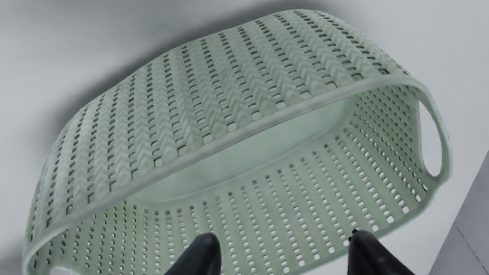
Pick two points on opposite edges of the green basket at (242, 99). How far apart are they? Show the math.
Real size ≈ 19.8 cm
Edge pixels: (22, 255), (420, 82)
Size in the image = √((420 − 22)² + (255 − 82)²) = 434 px
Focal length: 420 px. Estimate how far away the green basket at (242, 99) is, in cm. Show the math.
Distance = focal length × real size ÷ size in the image = 420 × 19.8 ÷ 434 = 19.2 cm
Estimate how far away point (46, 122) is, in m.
0.254
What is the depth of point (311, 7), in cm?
25.2
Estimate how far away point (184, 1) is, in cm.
22.5
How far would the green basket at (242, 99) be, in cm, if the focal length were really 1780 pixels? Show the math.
Distance = focal length × real size ÷ size in the image = 1780 × 19.8 ÷ 434 = 81.2 cm
